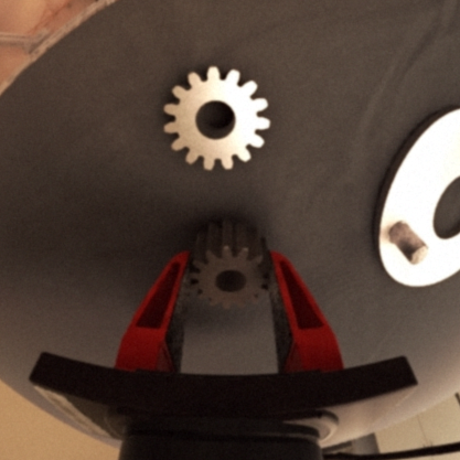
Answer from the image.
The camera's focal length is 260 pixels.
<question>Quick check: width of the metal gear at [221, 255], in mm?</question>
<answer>39 mm</answer>
